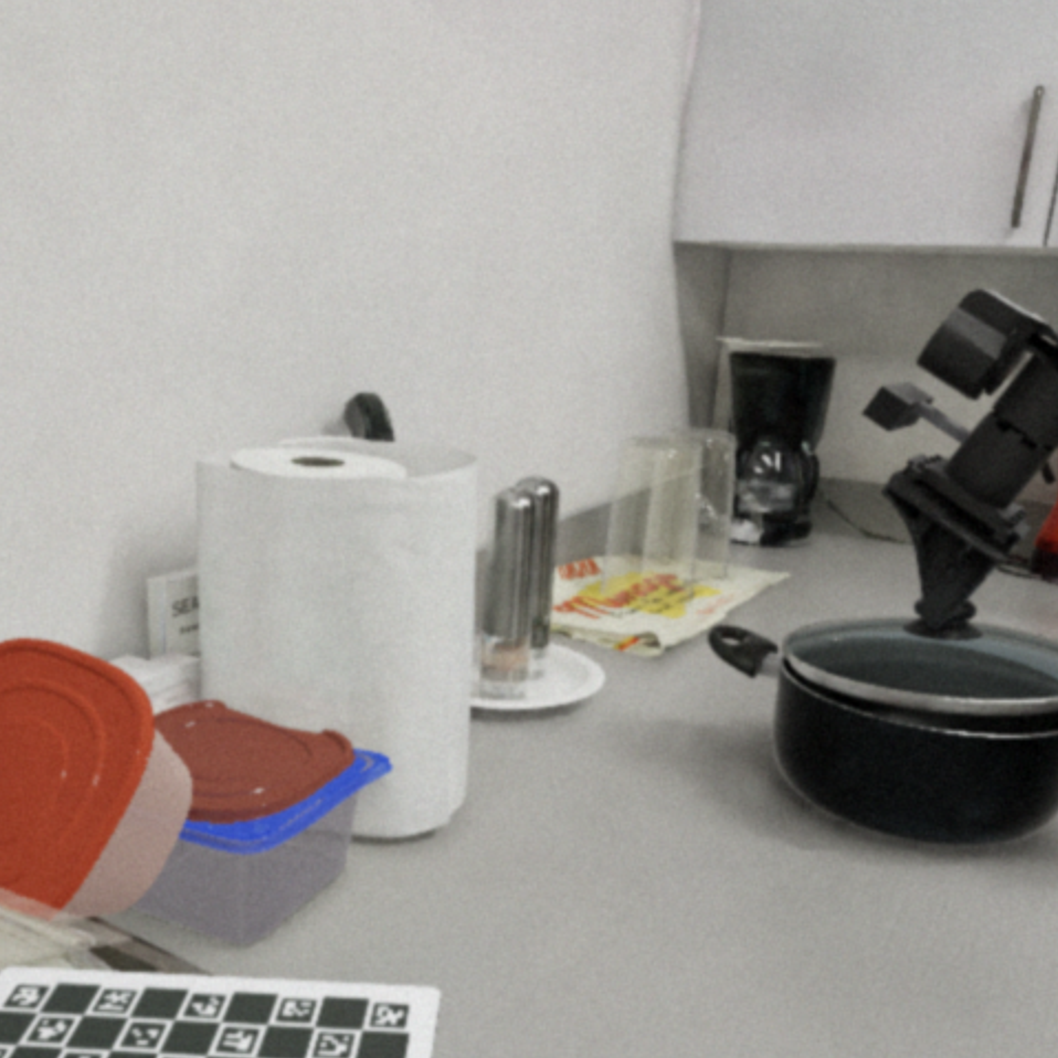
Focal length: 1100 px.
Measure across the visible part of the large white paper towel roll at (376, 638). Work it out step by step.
Actual size ≈ 21.2 cm
Opposite edges: (199, 638), (472, 638)
Size in the image = 472 - 199 = 273 px
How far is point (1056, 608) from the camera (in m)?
1.593
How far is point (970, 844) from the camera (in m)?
0.866
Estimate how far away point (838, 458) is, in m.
2.018
